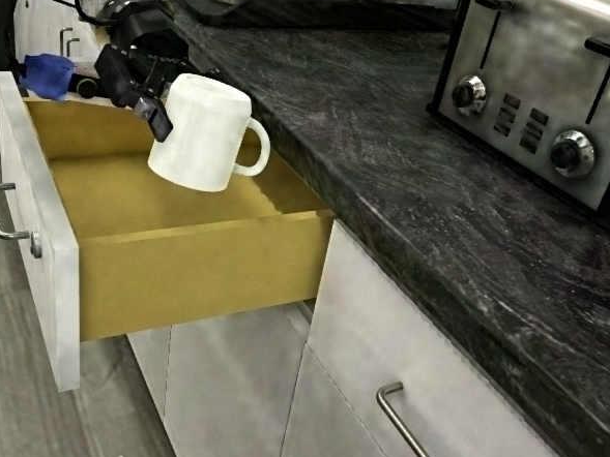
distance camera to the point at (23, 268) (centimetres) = 180
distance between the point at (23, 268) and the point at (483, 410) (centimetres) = 158
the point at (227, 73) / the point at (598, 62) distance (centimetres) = 42
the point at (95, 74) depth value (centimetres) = 71
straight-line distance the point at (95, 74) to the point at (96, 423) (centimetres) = 93
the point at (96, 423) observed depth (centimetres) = 141
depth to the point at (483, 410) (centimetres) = 49
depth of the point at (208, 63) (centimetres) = 85
